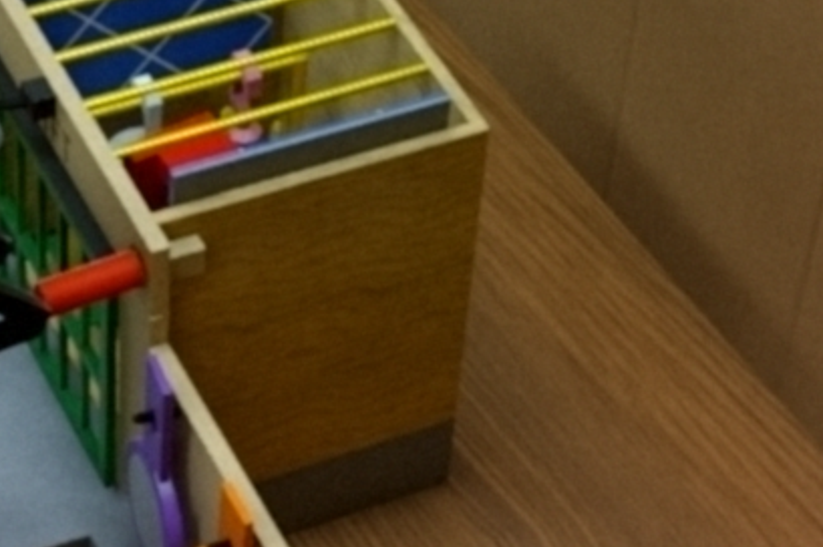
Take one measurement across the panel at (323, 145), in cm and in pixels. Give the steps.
Actual span ≈ 12.5 cm
Endpoints: (169, 189), (450, 109)
Span in the image = √((450 - 169)² + (189 - 109)²) = 292 px
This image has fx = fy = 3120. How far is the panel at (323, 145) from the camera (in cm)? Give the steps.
Depth = focal length · actual span / span in the image = 3120 · 12.5 / 292 = 133.6 cm
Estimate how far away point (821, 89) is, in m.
1.382
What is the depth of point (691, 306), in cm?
153.3
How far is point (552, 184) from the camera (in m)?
1.595
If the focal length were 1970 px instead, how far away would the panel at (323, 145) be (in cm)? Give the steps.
Depth = focal length · actual span / span in the image = 1970 · 12.5 / 292 = 84.3 cm
